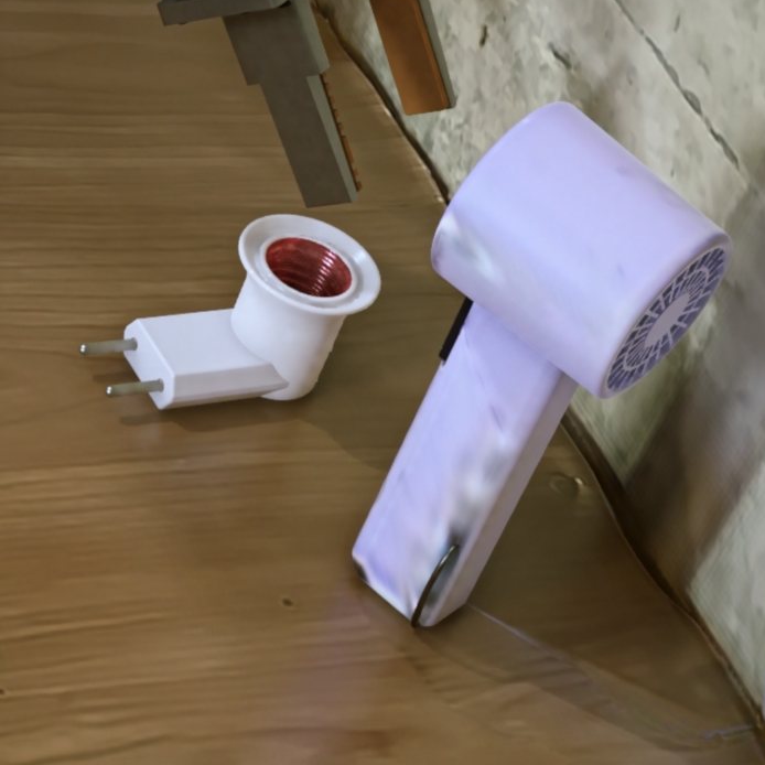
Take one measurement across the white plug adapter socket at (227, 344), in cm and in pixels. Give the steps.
Real size ~ 8.1 cm
Opposite edges: (152, 398), (363, 248)
Size in the image = sqrt((363 - 152)**2 + (398 - 248)**2) = 259 px
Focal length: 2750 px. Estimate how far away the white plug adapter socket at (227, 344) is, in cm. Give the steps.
Depth = focal length * real size / size in the image = 2750 * 8.1 / 259 = 86.0 cm
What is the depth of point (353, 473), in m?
0.84
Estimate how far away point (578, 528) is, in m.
0.86
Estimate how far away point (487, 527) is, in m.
0.78
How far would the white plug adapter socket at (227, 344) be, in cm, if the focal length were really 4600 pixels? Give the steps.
Depth = focal length * real size / size in the image = 4600 * 8.1 / 259 = 143.9 cm
